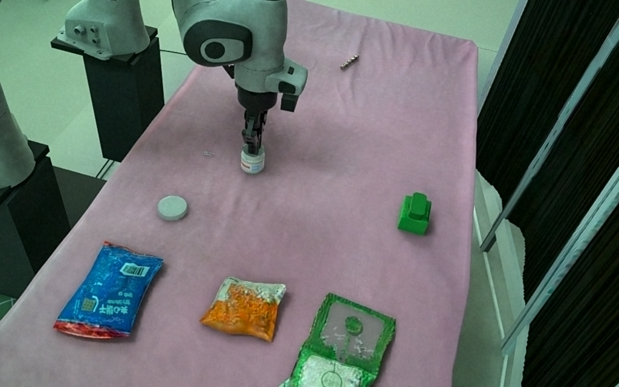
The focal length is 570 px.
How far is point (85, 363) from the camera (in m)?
0.863
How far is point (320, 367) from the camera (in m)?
0.884
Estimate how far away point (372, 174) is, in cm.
122.4
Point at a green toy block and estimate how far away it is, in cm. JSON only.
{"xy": [414, 210], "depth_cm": 108.9}
